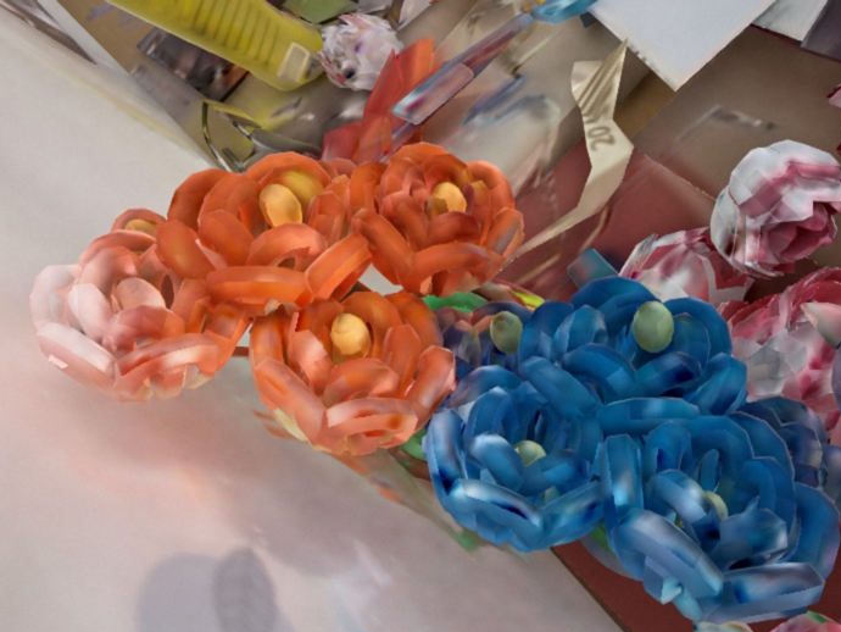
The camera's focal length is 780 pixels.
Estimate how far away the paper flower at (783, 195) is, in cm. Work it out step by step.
Real span ~ 4.4 cm
Edges: (754, 276), (803, 144)
Span in the image = sqrt((803 - 754)**2 + (276 - 144)**2) = 141 px
Distance = focal length * real span / span in the image = 780 * 4.4 / 141 = 24.3 cm
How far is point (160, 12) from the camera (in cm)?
44.6
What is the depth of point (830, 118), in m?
0.30
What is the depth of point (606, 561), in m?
0.24
